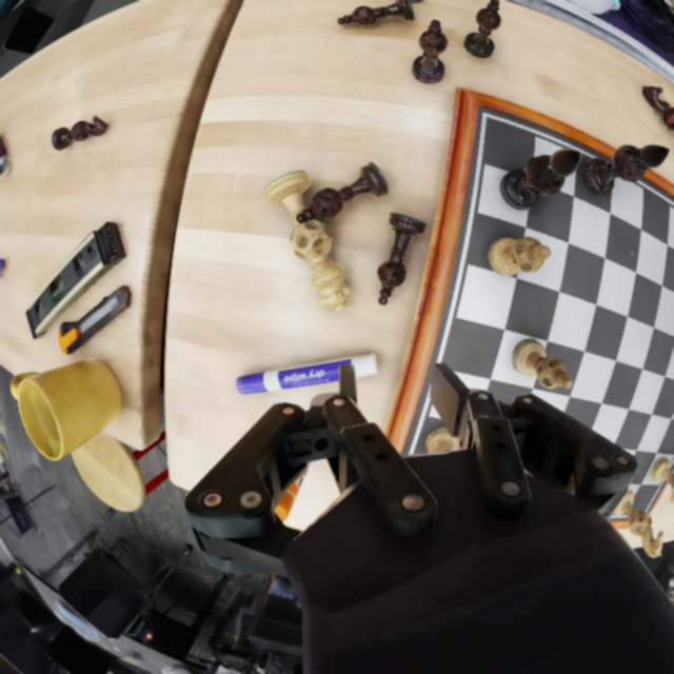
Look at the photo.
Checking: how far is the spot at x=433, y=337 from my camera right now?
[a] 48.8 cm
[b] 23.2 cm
[b]
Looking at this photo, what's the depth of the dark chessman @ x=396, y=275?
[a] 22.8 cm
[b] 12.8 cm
[a]
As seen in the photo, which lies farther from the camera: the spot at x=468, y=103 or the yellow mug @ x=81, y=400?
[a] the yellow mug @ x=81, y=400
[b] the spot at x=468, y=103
[a]
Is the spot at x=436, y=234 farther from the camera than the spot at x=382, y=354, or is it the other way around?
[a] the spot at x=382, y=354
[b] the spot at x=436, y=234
[a]
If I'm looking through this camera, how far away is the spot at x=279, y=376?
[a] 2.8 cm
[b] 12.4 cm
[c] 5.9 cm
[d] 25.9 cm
[d]
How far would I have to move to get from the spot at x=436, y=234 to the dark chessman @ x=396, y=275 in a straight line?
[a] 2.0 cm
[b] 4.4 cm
[b]
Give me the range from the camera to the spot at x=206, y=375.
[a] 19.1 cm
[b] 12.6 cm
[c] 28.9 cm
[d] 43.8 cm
[c]
